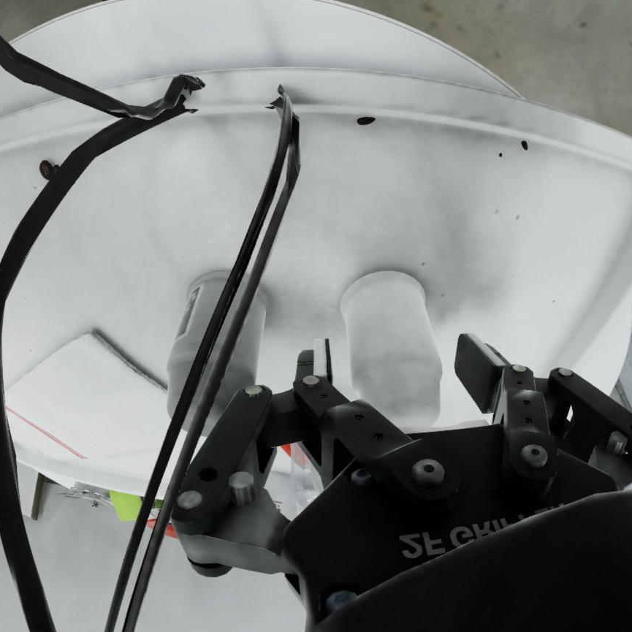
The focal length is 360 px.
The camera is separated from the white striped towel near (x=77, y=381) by 234 mm.
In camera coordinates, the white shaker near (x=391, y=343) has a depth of 138 mm.
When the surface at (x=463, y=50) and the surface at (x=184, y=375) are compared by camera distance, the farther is the surface at (x=463, y=50).
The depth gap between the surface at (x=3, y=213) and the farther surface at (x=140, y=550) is 752 mm.
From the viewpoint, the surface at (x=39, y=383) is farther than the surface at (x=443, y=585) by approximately 211 mm.
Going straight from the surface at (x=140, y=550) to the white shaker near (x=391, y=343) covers 1219 mm.
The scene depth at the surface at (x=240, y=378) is 139 mm.
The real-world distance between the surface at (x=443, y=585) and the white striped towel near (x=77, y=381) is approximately 287 mm.
